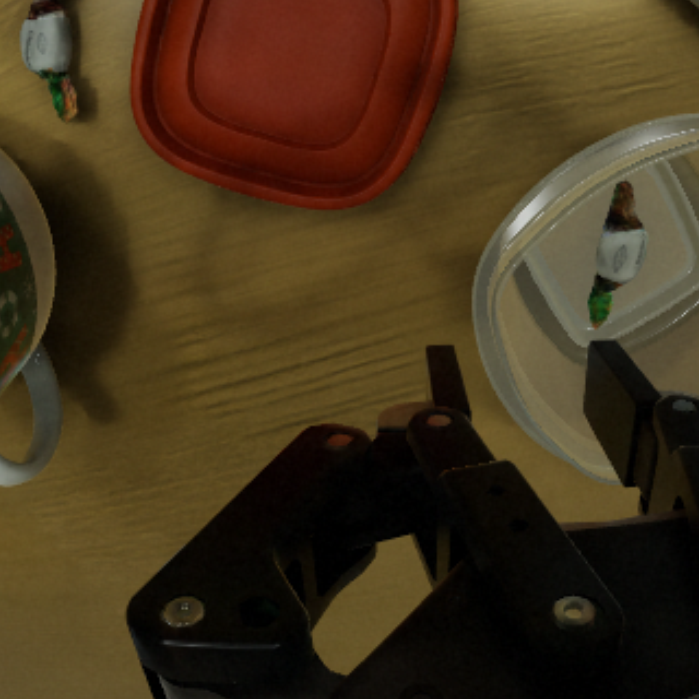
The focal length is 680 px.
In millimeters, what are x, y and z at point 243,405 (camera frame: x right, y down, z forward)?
(-48, 25, 305)

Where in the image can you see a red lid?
(324, 97)

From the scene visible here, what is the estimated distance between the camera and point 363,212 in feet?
0.851

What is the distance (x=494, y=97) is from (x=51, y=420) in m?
0.224

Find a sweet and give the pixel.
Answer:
(38, 38)

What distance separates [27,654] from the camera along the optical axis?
425 mm

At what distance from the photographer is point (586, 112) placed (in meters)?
0.235

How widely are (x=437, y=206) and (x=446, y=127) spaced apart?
0.031 meters

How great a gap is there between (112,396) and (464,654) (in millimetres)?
263

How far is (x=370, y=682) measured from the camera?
74 mm

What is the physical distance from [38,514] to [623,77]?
0.363 metres

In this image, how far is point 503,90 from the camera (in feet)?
0.765

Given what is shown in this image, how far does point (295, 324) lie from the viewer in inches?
11.19

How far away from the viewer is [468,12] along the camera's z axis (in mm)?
220

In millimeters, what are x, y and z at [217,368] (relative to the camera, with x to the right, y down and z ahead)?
(-58, 9, 297)

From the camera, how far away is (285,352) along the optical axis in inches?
11.46
